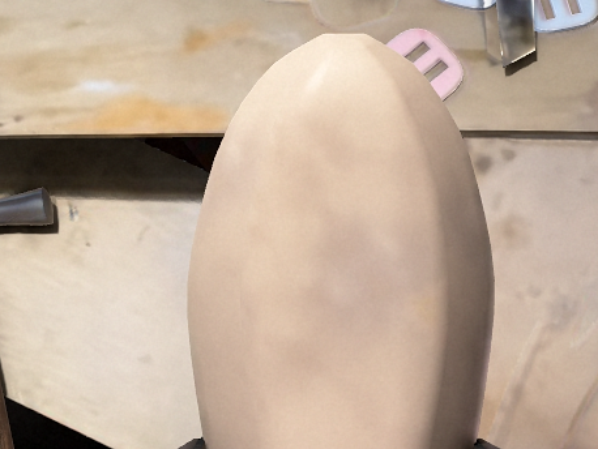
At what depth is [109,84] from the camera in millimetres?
501

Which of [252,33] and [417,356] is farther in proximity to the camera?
[252,33]

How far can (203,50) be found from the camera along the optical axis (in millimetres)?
502

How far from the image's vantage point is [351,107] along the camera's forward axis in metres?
0.16

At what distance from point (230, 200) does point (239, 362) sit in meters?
0.03

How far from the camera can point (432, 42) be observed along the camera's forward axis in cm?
49.1

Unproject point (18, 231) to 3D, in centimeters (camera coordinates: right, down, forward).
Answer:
(-16.7, 0.4, 55.6)

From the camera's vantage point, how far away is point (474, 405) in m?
0.19

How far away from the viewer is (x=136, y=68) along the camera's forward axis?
502 mm

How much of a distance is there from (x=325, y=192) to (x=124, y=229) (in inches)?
15.93

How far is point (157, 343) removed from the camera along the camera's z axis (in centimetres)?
53.1

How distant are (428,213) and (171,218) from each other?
40.1cm

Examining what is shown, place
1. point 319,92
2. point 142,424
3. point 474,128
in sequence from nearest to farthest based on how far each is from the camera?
point 319,92 < point 474,128 < point 142,424

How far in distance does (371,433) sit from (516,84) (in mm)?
349

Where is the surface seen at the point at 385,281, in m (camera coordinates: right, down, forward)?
(0.016, 0.010, 0.168)

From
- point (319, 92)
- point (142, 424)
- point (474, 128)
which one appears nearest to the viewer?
point (319, 92)

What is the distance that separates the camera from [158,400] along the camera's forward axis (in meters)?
0.52

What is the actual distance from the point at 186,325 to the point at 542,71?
24.3cm

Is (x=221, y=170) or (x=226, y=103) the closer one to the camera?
(x=221, y=170)

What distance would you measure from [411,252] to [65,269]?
0.41m

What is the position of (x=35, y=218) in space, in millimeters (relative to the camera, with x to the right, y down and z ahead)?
(-152, -3, 539)

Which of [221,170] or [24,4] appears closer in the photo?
[221,170]

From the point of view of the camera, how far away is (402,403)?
0.17 metres
